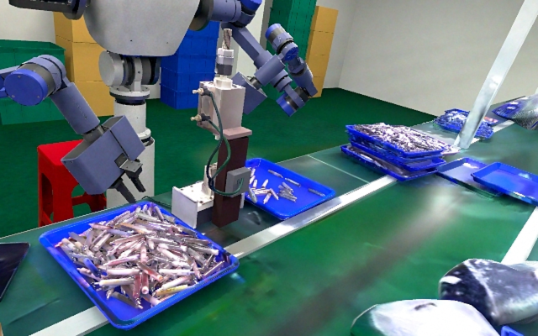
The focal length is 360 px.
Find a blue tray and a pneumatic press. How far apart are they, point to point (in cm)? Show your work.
Blue tray: pixel (365, 155), depth ≈ 148.9 cm
Pneumatic press: pixel (219, 94), depth ≈ 79.1 cm
Difference across the image ≈ 52.5 cm
Depth difference = 148.9 − 79.1 = 69.8 cm
Total distance = √(difference across the image² + depth difference²) = √(52.5² + 69.8²) = 87.3 cm
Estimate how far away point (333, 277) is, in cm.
79.1
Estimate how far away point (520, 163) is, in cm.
184.5
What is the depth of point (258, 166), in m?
1.292
